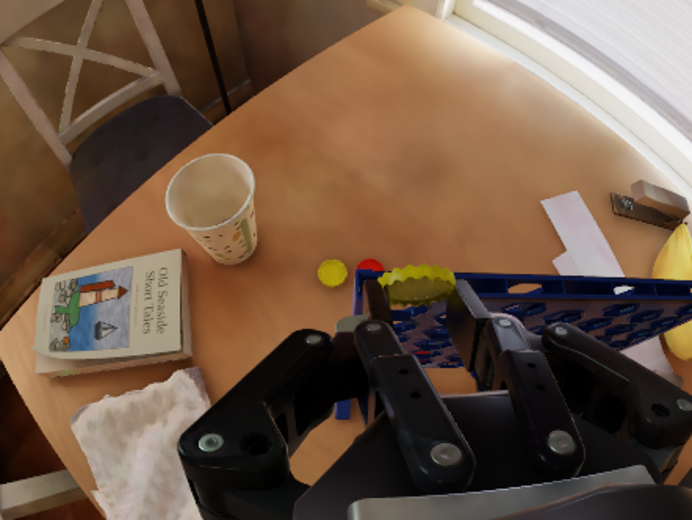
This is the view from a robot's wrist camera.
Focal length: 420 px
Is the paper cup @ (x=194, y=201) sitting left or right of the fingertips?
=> Left
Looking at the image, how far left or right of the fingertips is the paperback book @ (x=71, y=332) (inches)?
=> Left 12.8 inches
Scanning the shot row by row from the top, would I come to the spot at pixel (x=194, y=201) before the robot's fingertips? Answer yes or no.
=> Yes
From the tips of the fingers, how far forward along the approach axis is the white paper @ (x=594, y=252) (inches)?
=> Around 11.7 inches
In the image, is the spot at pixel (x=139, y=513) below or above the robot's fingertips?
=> Below
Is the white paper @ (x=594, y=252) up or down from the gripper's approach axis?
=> Down
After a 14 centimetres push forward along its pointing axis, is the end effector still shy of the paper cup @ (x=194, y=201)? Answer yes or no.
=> Yes
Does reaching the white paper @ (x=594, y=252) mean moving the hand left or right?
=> Right
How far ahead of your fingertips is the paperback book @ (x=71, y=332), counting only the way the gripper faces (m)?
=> Around 0.197 metres
